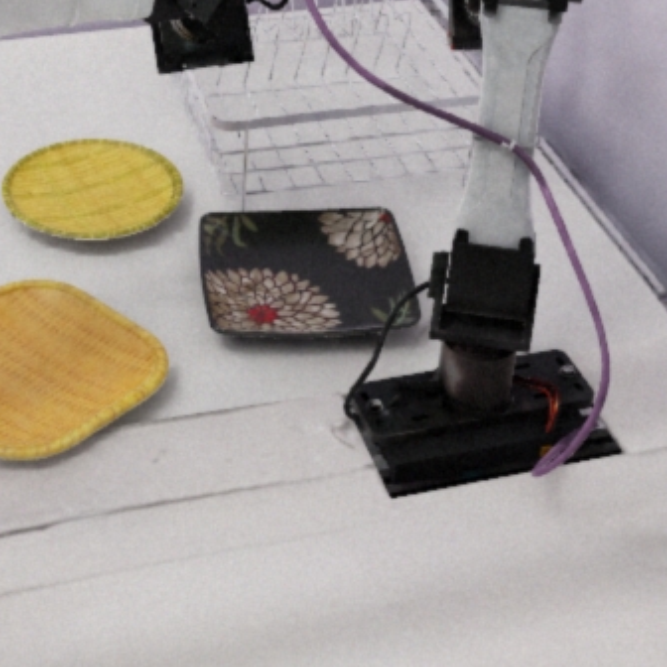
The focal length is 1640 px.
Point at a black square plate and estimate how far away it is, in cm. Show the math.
Location: (282, 290)
Edge pixels: (200, 276), (410, 270)
Size in the image = √((410 - 200)² + (276 - 270)²) = 210 px
Real size ≈ 19.6 cm
Depth = focal length × real size / size in the image = 1640 × 19.6 / 210 = 153.1 cm
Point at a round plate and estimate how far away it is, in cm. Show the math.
Location: (66, 179)
Edge pixels: (1, 189), (182, 189)
Size in the image = 182 - 1 = 181 px
Real size ≈ 17.9 cm
Depth = focal length × real size / size in the image = 1640 × 17.9 / 181 = 162.2 cm
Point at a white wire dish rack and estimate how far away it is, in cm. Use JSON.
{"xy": [322, 118], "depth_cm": 159.6}
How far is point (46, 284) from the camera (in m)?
1.49
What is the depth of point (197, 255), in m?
1.58
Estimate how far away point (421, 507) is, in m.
1.29
